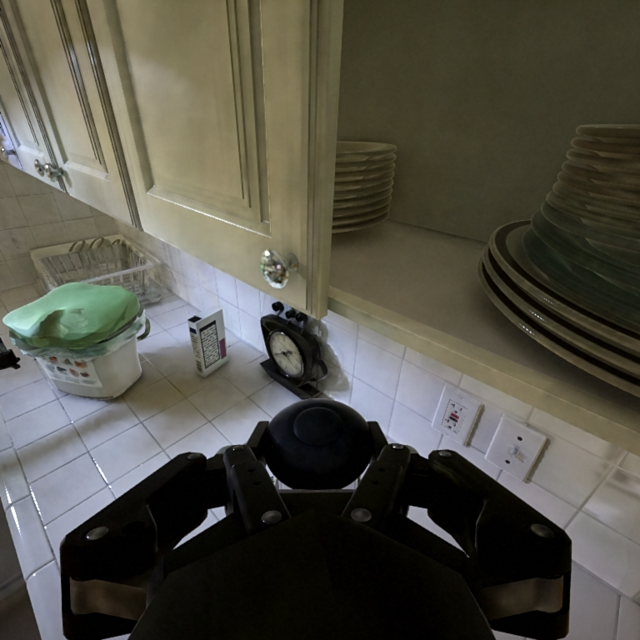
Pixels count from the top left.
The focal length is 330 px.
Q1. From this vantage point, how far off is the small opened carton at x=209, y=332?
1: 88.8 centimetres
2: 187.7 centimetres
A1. 1

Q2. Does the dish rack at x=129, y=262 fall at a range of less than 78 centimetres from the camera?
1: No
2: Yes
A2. 1

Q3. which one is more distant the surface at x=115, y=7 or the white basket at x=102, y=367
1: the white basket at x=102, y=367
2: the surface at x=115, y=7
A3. 1

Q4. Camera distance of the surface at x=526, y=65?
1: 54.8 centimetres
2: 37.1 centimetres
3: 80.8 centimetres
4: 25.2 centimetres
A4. 2

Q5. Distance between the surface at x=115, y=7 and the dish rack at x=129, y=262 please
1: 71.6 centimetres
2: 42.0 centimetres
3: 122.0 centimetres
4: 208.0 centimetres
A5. 3

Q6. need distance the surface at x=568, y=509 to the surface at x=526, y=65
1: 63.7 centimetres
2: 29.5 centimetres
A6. 1

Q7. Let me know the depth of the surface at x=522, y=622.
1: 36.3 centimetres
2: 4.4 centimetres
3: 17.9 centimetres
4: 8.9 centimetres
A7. 4

